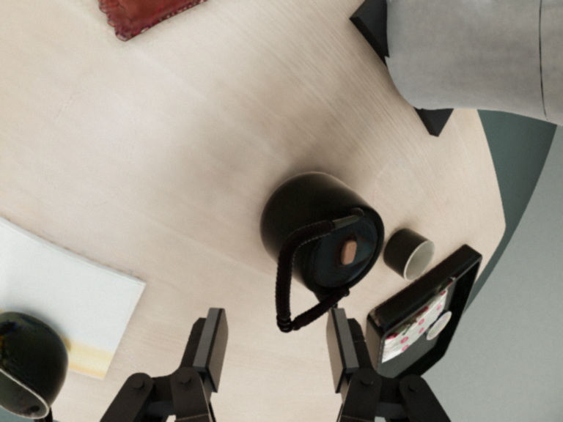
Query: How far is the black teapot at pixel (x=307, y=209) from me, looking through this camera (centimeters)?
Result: Around 19.5 centimeters
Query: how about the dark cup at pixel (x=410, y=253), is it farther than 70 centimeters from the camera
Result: No
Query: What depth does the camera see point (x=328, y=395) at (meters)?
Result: Around 0.465 meters
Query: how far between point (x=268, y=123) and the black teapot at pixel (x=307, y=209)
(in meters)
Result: Around 0.074 meters
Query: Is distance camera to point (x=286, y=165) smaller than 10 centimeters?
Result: No
